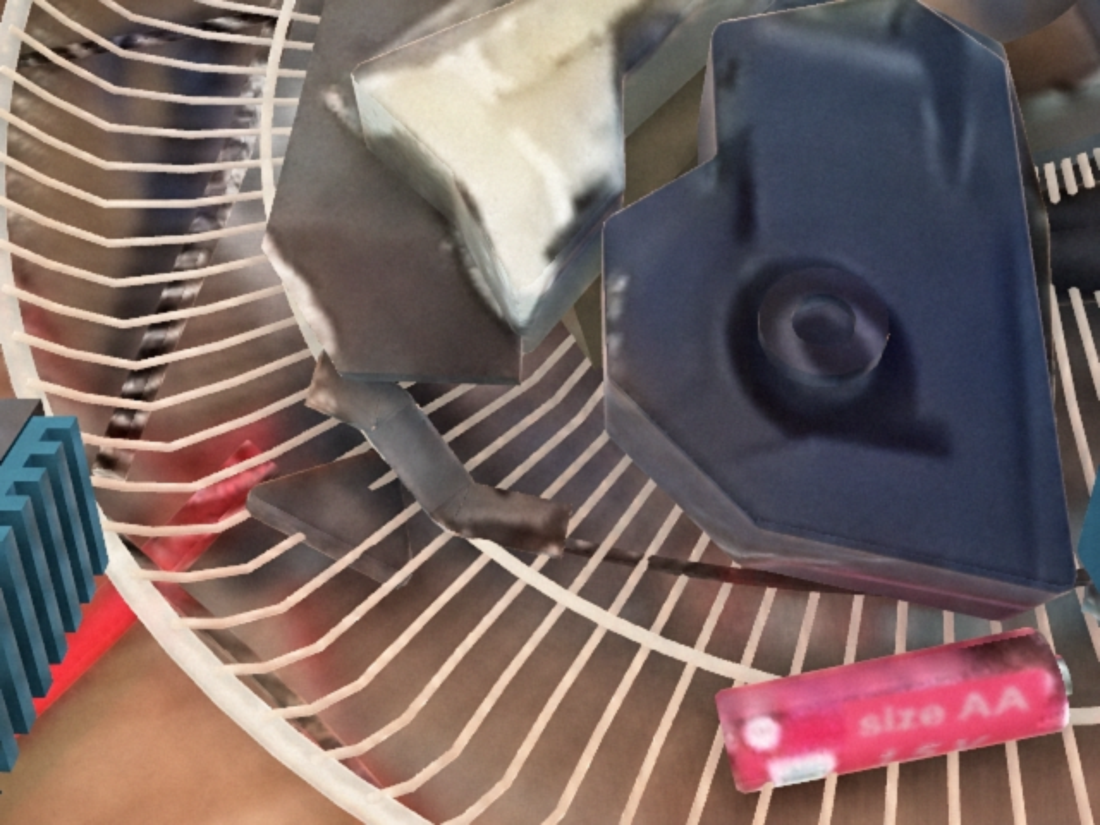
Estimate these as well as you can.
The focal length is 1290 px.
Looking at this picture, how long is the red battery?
45 millimeters

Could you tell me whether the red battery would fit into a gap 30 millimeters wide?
yes

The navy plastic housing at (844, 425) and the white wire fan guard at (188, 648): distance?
91 millimeters

